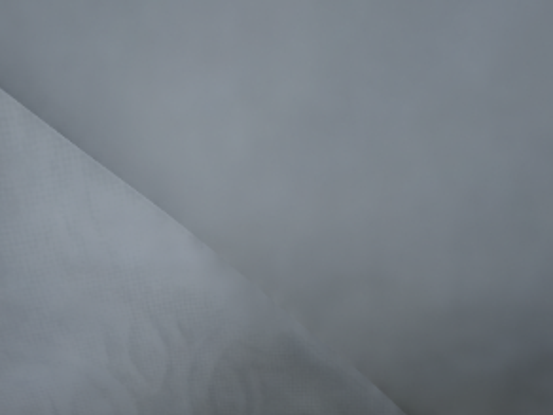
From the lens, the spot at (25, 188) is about 0.075 m away.
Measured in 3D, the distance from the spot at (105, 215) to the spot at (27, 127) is 0.024 m.
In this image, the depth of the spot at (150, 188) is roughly 0.085 m.
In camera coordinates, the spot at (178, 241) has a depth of 0.087 m.
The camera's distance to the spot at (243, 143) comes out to 0.086 m.
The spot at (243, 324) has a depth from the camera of 0.096 m.
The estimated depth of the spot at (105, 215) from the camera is 0.081 m.
